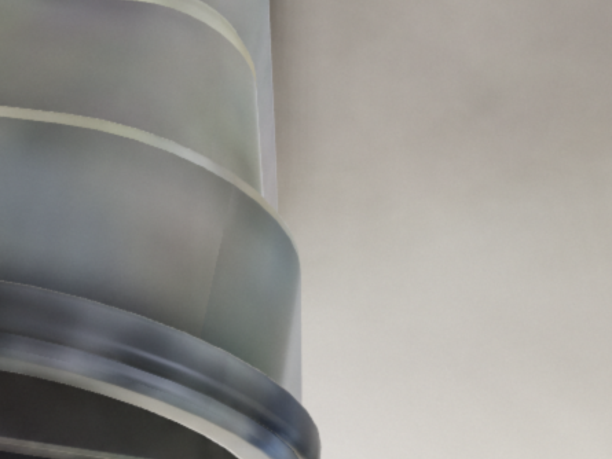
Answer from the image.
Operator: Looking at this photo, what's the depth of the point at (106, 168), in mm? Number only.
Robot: 75
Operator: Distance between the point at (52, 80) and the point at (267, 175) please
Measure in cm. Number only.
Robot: 5.4
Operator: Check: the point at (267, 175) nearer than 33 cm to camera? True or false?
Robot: True.
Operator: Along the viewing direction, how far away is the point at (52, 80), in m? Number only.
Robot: 0.085
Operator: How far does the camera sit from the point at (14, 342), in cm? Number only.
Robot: 6.3
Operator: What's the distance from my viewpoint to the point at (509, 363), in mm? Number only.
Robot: 202
